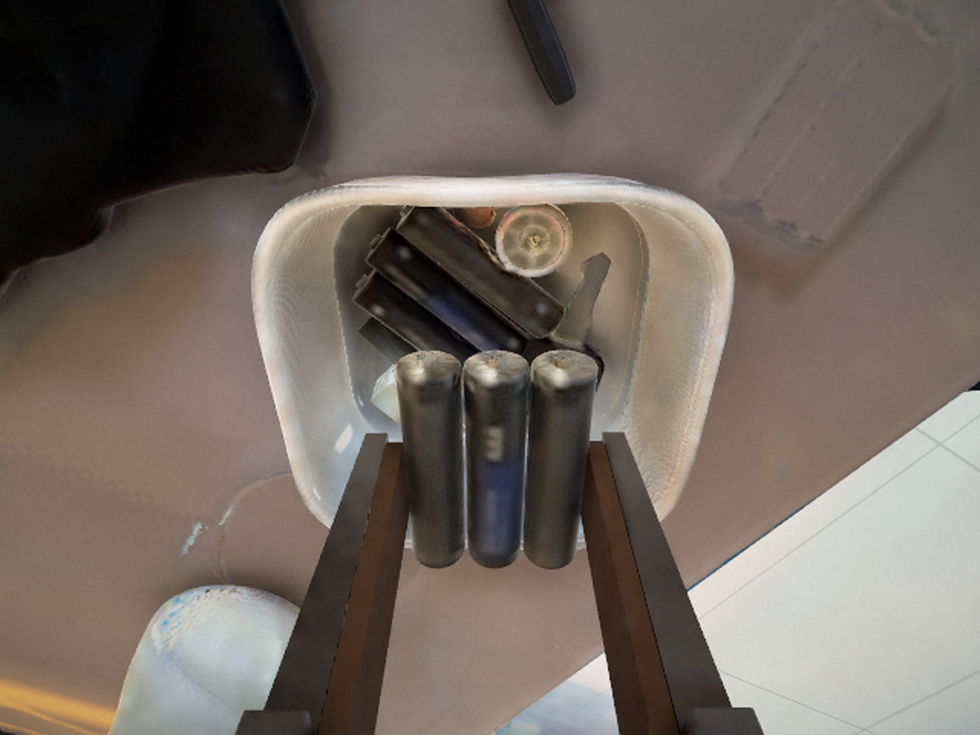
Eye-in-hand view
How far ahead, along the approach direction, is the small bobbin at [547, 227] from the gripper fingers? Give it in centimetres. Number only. 4.7
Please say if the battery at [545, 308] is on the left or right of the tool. right
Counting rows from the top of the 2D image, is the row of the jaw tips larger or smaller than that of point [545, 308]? larger
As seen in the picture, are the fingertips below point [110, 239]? yes
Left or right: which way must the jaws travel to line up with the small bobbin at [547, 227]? right
